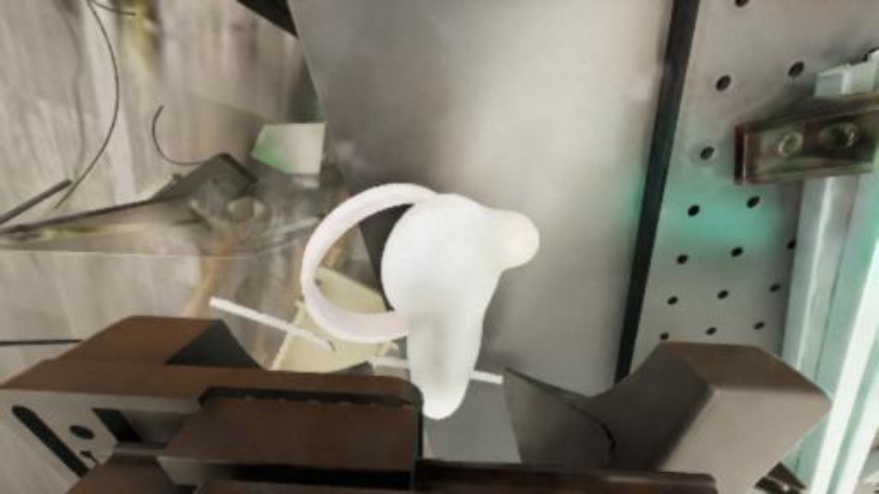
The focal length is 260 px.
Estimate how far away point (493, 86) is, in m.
0.112
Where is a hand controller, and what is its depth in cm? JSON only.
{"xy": [455, 246], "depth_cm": 9.6}
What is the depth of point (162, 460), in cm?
3.0
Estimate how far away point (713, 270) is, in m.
0.134
